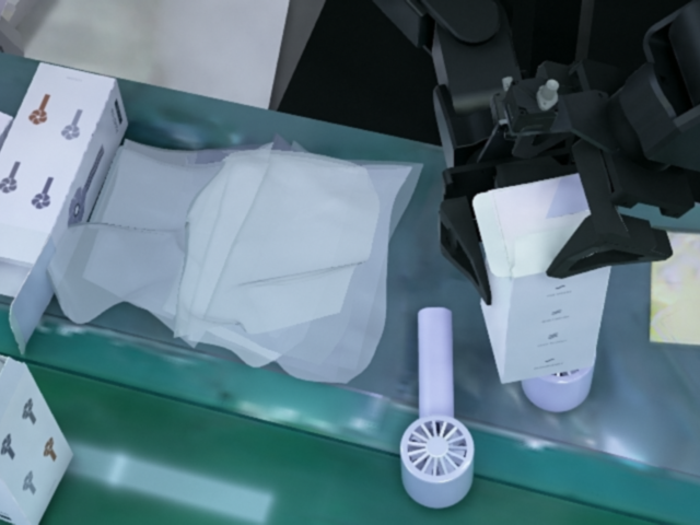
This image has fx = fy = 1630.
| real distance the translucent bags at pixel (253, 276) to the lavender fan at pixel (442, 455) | 0.21 metres |
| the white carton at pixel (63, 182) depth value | 1.36 metres |
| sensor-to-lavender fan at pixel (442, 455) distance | 1.23 metres |
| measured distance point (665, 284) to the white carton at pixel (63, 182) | 0.51 metres |
